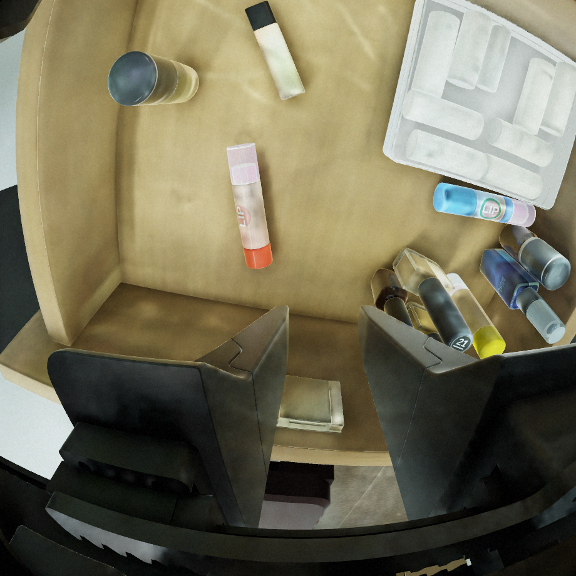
How far are the fingers' ends from the lip balm stick at (464, 205)? 11.7 centimetres
Is the beige nail polish bottle at (415, 270) right of the gripper or left of it? Right
fingertips to the pink lip product tube at (250, 218) under 4 centimetres? No
How much approach distance remains between the fingertips and the beige nail polish bottle at (415, 270)? 6.6 centimetres
Along the approach axis only, how far from the fingertips to pixel (283, 130)? 8.4 centimetres
wrist view, fingers at pixel (283, 130), up or down? Up
Should you shift left or right to be lined up with pixel (342, 83)? Right
left or right of the jaws: pixel (448, 202) Right
